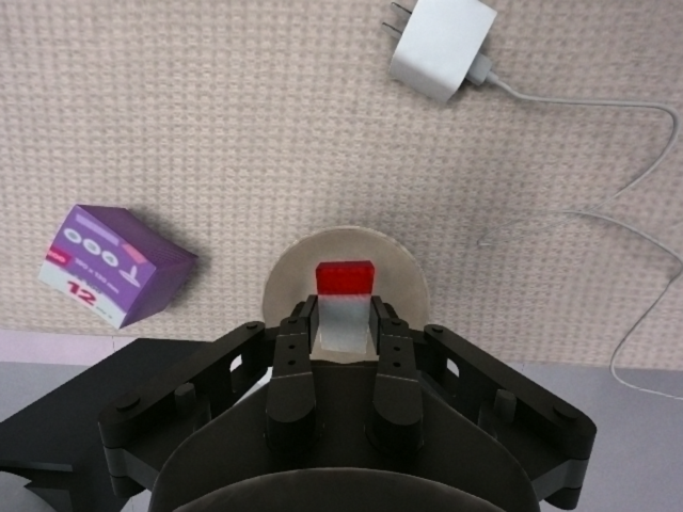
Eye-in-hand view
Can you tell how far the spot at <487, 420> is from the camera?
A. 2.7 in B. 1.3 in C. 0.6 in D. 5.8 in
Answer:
A
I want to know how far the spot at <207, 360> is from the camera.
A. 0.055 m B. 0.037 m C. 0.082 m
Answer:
C
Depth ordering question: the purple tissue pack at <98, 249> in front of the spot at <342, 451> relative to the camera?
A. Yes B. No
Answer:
B
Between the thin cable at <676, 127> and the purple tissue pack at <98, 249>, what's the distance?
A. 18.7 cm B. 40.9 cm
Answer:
B
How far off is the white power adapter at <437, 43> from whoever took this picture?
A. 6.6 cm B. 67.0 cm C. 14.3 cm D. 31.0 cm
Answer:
C
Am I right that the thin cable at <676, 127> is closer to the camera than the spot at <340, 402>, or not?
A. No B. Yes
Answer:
A
